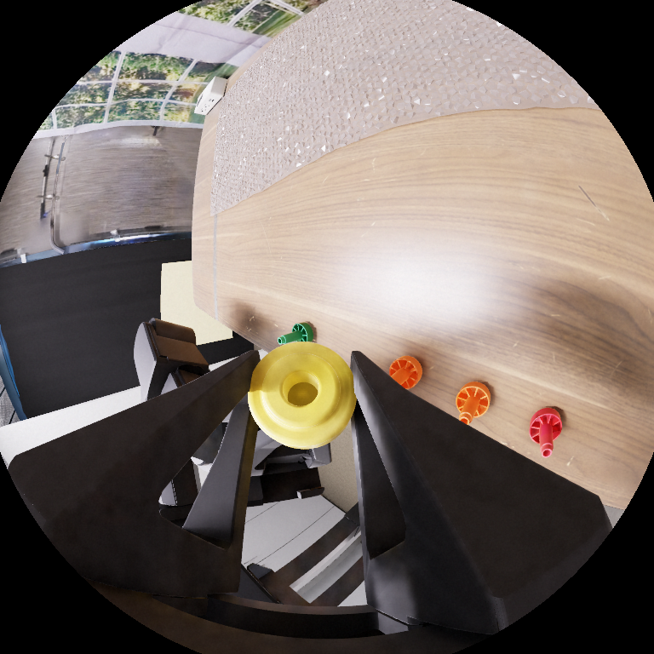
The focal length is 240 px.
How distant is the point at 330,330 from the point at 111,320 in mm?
1806

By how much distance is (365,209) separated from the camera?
24.2 cm

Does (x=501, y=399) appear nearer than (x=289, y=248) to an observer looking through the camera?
Yes

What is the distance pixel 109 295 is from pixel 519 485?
6.438 feet

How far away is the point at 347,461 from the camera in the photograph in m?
1.687

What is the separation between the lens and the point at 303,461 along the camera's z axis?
0.453ft

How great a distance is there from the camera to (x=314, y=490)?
14.4 centimetres

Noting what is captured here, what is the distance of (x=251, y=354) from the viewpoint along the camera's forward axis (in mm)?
72

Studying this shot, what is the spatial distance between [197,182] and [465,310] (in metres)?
0.785

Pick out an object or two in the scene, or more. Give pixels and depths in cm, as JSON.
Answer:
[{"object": "yellow toy", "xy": [289, 410], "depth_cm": 6.3}, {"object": "white box", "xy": [208, 97], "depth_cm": 40.2}, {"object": "orange toy", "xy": [475, 394], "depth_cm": 18.5}, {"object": "red toy", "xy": [539, 422], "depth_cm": 14.8}]

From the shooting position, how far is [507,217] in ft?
0.486

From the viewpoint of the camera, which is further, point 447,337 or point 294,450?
point 447,337

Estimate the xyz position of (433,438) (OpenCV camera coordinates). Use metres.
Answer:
(0.014, 0.015, 0.028)

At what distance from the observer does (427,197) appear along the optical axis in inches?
7.63

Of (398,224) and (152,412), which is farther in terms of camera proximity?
(398,224)

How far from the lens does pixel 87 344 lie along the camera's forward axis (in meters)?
1.110

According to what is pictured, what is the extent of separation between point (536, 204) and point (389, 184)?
5.79 inches

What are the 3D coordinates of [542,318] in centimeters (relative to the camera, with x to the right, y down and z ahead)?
(18.0, -0.7, 14.5)
